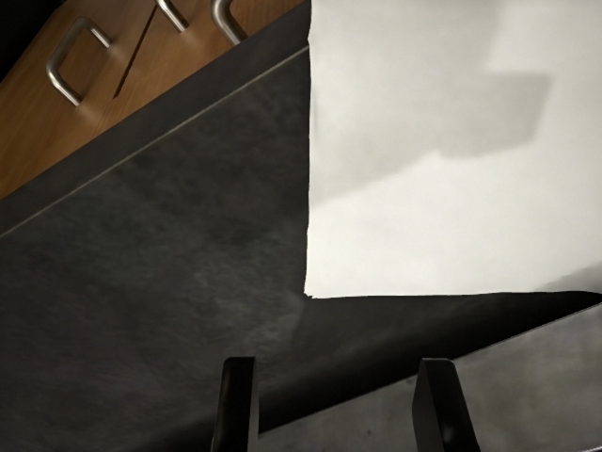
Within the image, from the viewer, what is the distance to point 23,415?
0.356 meters

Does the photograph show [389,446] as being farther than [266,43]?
Yes

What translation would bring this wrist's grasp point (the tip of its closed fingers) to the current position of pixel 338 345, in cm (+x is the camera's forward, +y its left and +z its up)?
(16.8, -1.1, -2.6)

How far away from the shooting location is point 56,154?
38.5 cm

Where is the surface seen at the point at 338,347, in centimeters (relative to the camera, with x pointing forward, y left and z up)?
(30.3, -2.0, -6.4)

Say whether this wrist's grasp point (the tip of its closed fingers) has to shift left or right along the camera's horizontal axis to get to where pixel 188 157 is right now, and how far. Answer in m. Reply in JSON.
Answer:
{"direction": "left", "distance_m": 0.051}

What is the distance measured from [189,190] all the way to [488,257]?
0.427 feet

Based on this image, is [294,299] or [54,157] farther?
[54,157]

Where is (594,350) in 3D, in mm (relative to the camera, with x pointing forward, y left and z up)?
(228, -117, -49)

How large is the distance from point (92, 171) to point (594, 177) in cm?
19.5

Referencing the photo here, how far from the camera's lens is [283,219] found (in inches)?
9.41

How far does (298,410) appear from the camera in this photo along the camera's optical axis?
34.9 centimetres

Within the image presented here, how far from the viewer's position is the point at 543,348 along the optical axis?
0.796 feet

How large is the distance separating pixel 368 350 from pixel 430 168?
0.126 m

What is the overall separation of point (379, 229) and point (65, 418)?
0.246 m

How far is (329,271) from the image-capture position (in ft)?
0.833

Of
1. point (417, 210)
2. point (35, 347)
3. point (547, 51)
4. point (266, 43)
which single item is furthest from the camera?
point (35, 347)

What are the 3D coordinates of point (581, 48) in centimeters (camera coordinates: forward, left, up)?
(18.1, -8.8, 5.6)

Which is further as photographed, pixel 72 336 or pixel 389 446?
pixel 72 336

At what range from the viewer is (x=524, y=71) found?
18.7 cm

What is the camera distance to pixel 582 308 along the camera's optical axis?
0.278m

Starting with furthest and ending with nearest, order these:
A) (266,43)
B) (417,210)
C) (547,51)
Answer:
(417,210), (266,43), (547,51)

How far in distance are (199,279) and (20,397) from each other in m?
0.162

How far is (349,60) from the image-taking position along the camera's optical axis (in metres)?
0.183

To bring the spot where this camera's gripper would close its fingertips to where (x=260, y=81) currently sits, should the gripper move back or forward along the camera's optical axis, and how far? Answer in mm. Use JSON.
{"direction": "forward", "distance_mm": 61}

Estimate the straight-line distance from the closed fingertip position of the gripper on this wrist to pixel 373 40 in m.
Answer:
0.106
